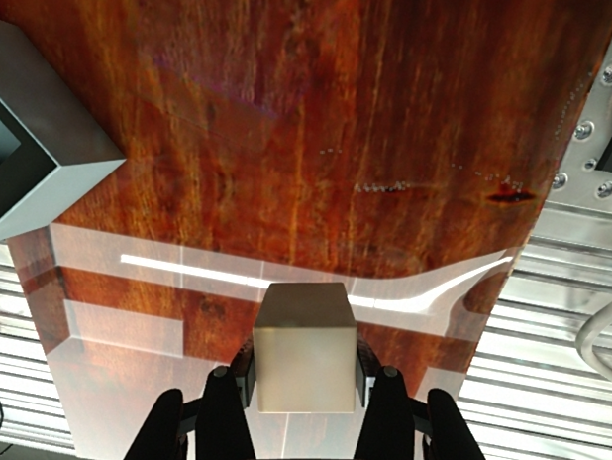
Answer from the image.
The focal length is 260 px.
Operator: between the light brown block located at (320, 348) and the spot at (408, 273) which is further from camera
(A) the spot at (408, 273)
(B) the light brown block located at (320, 348)
Robot: (A)
Operator: between the spot at (488, 459) and the spot at (177, 299) which is further from camera
(A) the spot at (177, 299)
(B) the spot at (488, 459)
Robot: (B)
Operator: between the spot at (372, 96) and the spot at (257, 442) which is further from camera
(A) the spot at (257, 442)
(B) the spot at (372, 96)
Robot: (A)
Operator: Based on this photo, what's the distance between the spot at (282, 227) and the light brown block located at (320, 348)?
(A) 8.6 centimetres
(B) 34.0 centimetres
(C) 17.1 centimetres
Robot: (C)
Operator: What depth would a depth sensor at the camera report for the spot at (282, 227)?
(A) 29.5 centimetres
(B) 73.0 centimetres
(C) 46.4 centimetres
Robot: (A)
Operator: Judge whether the spot at (125, 75) lies more than 50 centimetres away from the camera.
(A) Yes
(B) No
Robot: (B)
Operator: how far the spot at (177, 299) from the spot at (408, 273)
(A) 29.2 centimetres
(B) 5.9 centimetres
(C) 10.0 centimetres
(D) 17.1 centimetres
Robot: (A)
